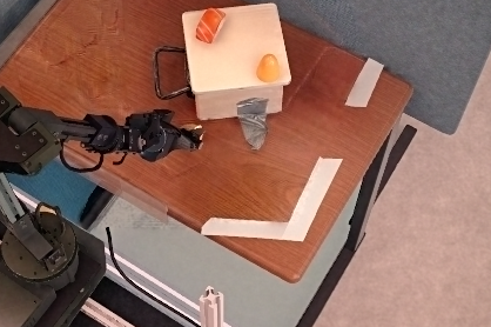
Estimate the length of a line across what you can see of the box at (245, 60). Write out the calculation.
True span ~ 14.8 cm
Opposite edges: (189, 67), (286, 56)
Span in pixels = sqrt((286 - 189)**2 + (67 - 56)**2) = 98 px
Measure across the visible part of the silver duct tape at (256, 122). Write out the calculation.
True span ~ 8.1 cm
Opposite edges: (253, 97), (253, 150)
Span in pixels = 150 - 97 = 53 px
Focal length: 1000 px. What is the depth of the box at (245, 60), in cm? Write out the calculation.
Distance from the camera = focal length * true span / span in pixels = 1000 * 14.8 / 98 = 151.0 cm
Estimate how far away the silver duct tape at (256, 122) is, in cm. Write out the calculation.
Distance from the camera = focal length * true span / span in pixels = 1000 * 8.1 / 53 = 152.8 cm
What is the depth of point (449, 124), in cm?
168.7
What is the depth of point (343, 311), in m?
2.152
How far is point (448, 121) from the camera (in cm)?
168.3
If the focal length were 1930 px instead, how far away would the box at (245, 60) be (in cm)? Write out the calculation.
Distance from the camera = focal length * true span / span in pixels = 1930 * 14.8 / 98 = 291.5 cm
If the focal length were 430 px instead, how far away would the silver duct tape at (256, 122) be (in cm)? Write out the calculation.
Distance from the camera = focal length * true span / span in pixels = 430 * 8.1 / 53 = 65.7 cm
